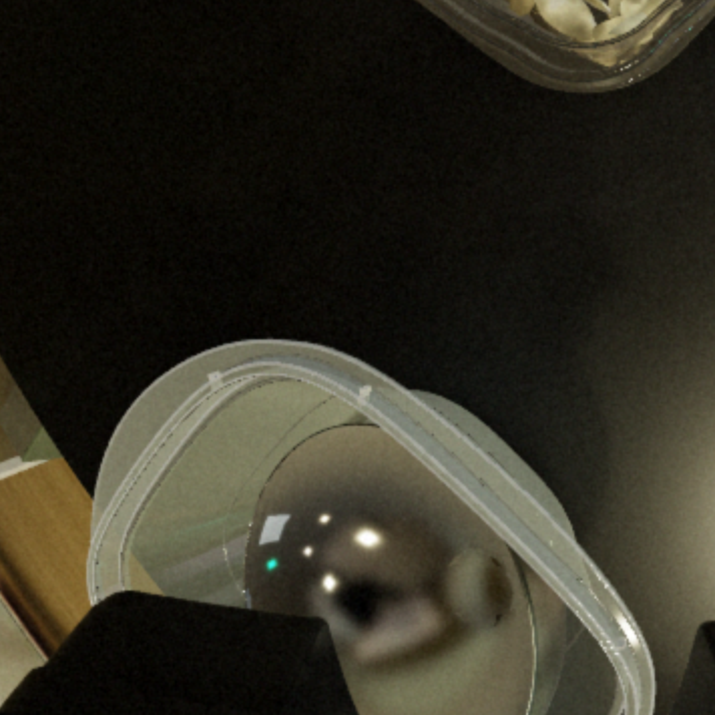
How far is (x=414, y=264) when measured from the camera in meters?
0.242

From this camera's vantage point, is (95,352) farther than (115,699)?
Yes

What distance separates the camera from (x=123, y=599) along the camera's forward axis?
0.053m

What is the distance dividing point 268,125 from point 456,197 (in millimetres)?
81

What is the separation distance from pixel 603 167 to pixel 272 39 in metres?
0.136

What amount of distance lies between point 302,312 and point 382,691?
0.482 feet

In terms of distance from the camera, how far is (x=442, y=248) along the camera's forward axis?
0.775ft

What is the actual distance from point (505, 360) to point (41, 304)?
238 millimetres

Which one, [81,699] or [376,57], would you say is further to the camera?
[376,57]

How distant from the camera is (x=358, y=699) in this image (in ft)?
0.796

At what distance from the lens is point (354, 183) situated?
0.808ft

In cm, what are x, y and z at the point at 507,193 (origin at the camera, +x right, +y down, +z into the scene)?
(4.9, -5.4, 22.2)

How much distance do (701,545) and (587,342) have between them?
3.28 inches

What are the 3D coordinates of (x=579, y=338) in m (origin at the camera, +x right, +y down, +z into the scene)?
(0.073, -0.006, 0.222)

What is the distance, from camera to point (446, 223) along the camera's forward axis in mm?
234

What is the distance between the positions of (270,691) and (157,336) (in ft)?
0.899

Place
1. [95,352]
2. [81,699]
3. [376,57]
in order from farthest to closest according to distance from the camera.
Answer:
1. [95,352]
2. [376,57]
3. [81,699]

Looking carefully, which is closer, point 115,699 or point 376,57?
point 115,699

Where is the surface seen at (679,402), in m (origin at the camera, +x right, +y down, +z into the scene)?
(0.104, 0.016, 0.211)

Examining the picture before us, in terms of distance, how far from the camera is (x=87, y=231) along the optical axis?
12.26 inches

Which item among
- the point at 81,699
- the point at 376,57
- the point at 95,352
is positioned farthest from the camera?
the point at 95,352

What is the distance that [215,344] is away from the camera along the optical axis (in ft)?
0.945

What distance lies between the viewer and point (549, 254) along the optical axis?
0.220m
